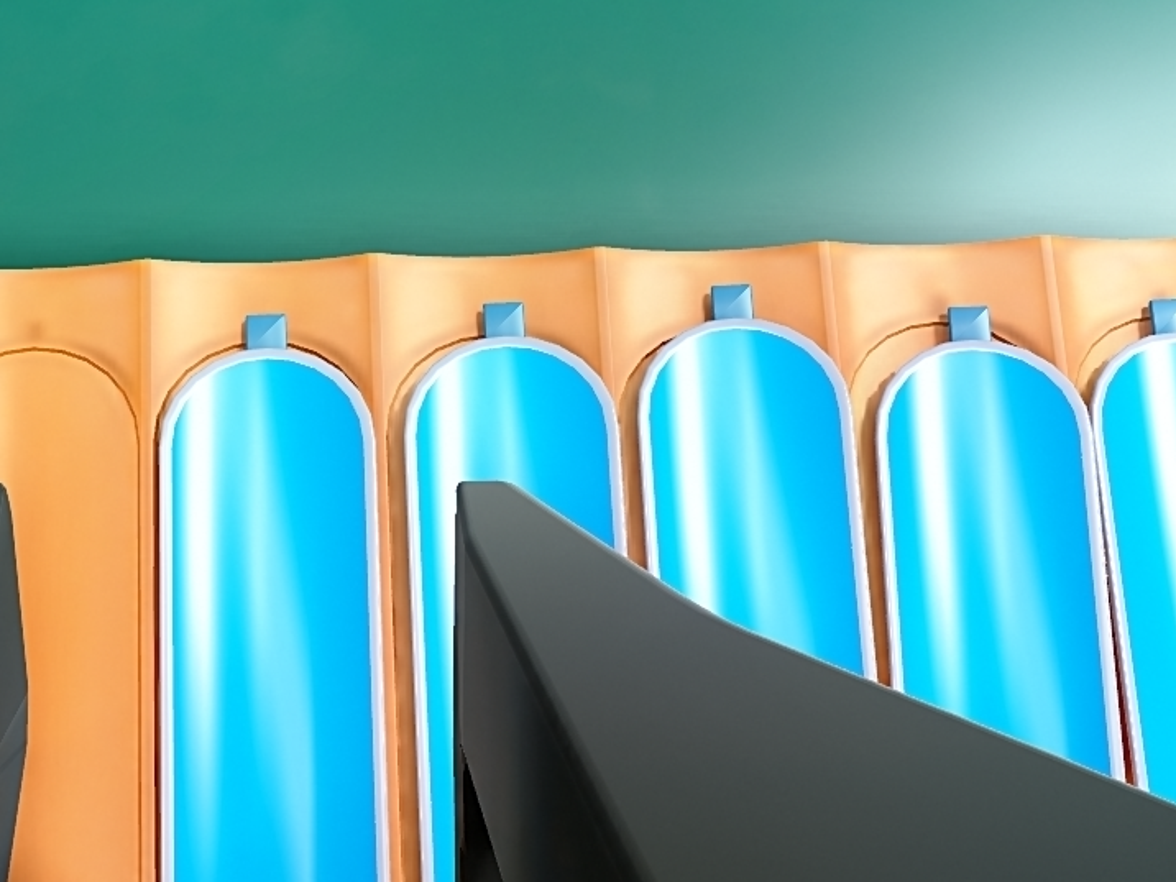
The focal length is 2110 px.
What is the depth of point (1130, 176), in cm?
16.4
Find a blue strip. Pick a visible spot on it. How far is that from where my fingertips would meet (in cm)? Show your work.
Where the fingertips would meet: pixel (237, 600), depth ≈ 10.4 cm
Blue strip: pixel (261, 603), depth ≈ 13.9 cm
Ahead = object depth − fingertip depth = 13.9 − 10.4 = 3.5 cm
Right of the fingertips ≈ -0.1 cm
Down from the fingertips ≈ 0.4 cm
Distance = √(ahead² + right² + down²) = √(3.5² + (-0.1)² + 0.4²) = 3.5 cm
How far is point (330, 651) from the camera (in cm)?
13.8
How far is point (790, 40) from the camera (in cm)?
16.6
